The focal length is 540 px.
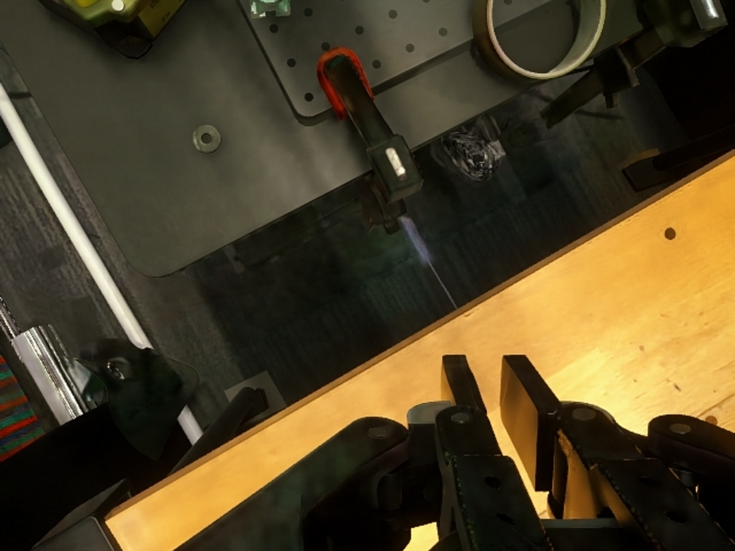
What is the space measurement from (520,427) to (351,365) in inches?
42.66

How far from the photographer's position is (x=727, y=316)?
374 mm

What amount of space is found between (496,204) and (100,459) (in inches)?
38.14

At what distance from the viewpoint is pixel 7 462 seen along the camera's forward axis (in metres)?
0.79

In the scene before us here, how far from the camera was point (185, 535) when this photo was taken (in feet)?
1.13

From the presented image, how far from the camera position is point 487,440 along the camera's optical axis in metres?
0.11

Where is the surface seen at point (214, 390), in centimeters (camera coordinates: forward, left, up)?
(119.0, 33.7, -25.3)

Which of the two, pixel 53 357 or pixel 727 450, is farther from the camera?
pixel 53 357

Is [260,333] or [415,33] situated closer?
[415,33]

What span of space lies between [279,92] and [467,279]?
0.92 metres

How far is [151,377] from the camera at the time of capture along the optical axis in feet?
3.66

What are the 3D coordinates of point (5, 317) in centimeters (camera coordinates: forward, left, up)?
(114.4, 76.5, -8.8)

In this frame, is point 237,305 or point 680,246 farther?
point 237,305

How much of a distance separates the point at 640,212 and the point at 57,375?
1.12 metres

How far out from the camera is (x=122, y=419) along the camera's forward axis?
1.08m

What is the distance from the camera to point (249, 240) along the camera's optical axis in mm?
1107

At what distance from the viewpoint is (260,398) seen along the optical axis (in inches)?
45.72

